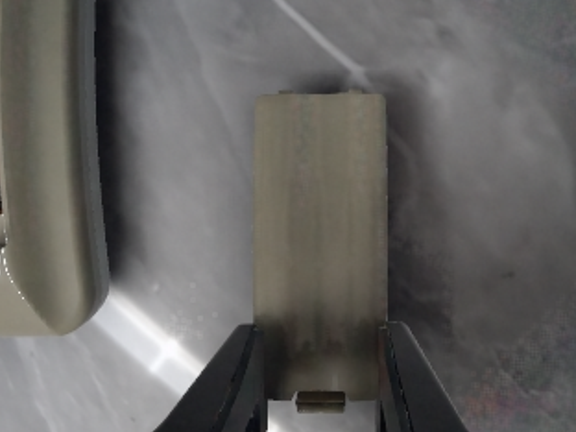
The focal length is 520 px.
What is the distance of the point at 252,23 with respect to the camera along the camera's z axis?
10.8cm

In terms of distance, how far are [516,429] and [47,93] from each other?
13.3 cm

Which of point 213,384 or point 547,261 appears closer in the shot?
point 213,384

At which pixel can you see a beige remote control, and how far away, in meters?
(0, 226), 0.094 meters

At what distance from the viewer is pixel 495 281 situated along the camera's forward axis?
0.111 meters

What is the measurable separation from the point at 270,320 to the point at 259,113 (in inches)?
1.51

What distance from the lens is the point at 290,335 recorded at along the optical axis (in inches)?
3.64

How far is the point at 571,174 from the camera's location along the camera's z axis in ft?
0.347

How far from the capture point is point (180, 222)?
116 mm

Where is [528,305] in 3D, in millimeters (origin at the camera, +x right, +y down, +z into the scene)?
(56, 20, 110)

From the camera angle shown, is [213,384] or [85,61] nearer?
[213,384]

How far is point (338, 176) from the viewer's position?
0.308 feet

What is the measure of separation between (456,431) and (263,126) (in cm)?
6.3

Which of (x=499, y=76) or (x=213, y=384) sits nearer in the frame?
(x=213, y=384)

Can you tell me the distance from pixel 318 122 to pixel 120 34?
5.3cm

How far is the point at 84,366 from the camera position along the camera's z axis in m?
0.123

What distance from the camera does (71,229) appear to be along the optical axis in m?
0.099

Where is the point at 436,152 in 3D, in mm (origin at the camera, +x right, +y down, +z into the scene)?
(32, -14, 108)
